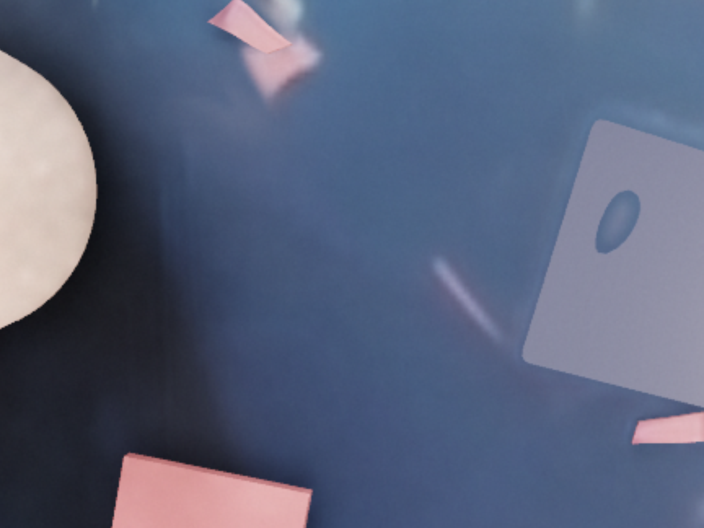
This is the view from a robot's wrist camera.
Query: How far from the camera would you say the plastic stencil at pixel (639, 320) is (centimetres)? Tell me briefly.
Result: 23.1 cm.
Query: How far from the camera would you say the spot at pixel (227, 476) is (centimetres)? Tell me briefly.
Result: 24.3 cm.
Query: How far from the camera would you say the spot at pixel (48, 189) is (centimetres)? Tell me briefly.
Result: 21.7 cm.
Query: How far from the camera would you say the spot at pixel (62, 121) is (centimetres)? Tell me briefly.
Result: 23.3 cm.
Query: How far from the camera would you say the spot at pixel (92, 209) is (centimetres)? Tell me briefly.
Result: 24.5 cm.
Query: How far from the camera would you say the spot at pixel (41, 106) is (centimetres)? Tell me briefly.
Result: 22.3 cm.
Query: So how far away from us is the spot at pixel (158, 488) in this picture (centimetres)? Tell me briefly.
Result: That's 24.5 cm.
